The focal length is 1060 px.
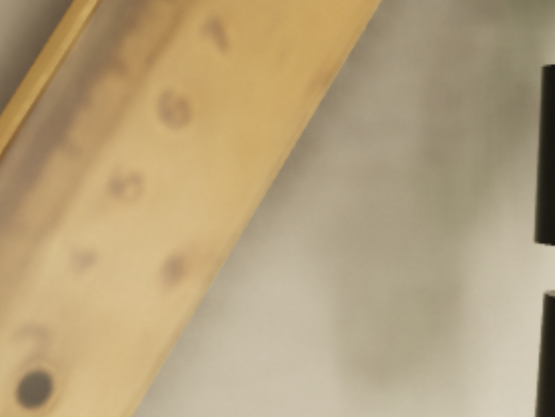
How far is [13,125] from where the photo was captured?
4.26 inches

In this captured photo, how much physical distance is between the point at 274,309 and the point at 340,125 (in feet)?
0.089

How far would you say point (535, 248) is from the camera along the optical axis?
186 mm

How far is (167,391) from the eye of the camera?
139 millimetres

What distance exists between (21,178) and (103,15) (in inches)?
0.76

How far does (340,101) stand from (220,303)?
0.105 ft

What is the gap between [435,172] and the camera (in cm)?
16.3

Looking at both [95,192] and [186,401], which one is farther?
[186,401]

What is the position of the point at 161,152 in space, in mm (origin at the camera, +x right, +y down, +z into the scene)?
(-13, -6, 121)

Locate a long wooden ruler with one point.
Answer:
(109, 186)

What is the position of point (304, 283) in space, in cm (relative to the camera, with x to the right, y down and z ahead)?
(0.4, 1.1, 15.1)

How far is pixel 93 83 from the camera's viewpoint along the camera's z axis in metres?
0.112

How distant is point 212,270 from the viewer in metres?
0.130

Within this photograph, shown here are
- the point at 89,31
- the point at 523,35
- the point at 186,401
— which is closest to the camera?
the point at 89,31

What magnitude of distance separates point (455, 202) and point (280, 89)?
49 millimetres

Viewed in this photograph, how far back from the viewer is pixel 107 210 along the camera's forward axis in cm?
11.8

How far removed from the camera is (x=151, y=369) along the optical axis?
0.419 feet

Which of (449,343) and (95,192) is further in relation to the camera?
(449,343)
